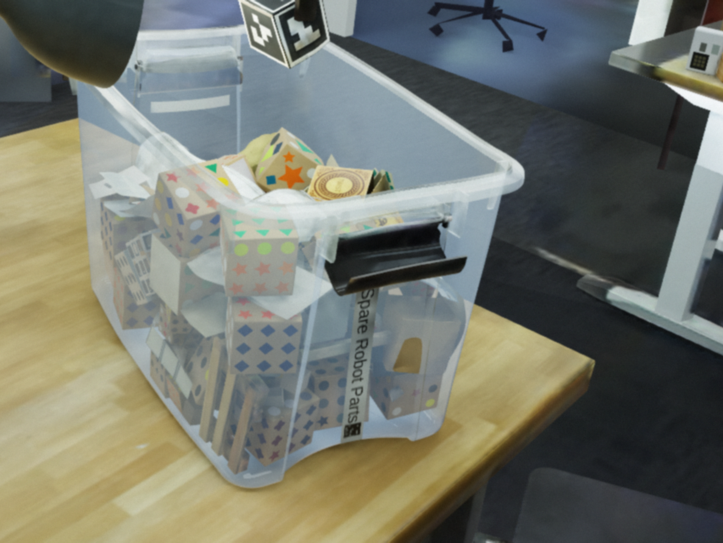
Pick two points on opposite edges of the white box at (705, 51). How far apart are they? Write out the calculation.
Physical size ≈ 10.5 cm
Edge pixels: (700, 73), (711, 28)
Size in the image = sqrt((711 - 700)^2 + (73 - 28)^2) = 46 px
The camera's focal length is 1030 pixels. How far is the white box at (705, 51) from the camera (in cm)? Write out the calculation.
Distance = focal length * physical size / size in the image = 1030 * 10.5 / 46 = 235.1 cm
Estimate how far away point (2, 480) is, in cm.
89.3
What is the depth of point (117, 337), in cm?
110.6
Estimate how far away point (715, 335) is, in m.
2.675
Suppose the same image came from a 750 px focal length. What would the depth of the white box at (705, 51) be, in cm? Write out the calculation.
Distance = focal length * physical size / size in the image = 750 * 10.5 / 46 = 171.2 cm
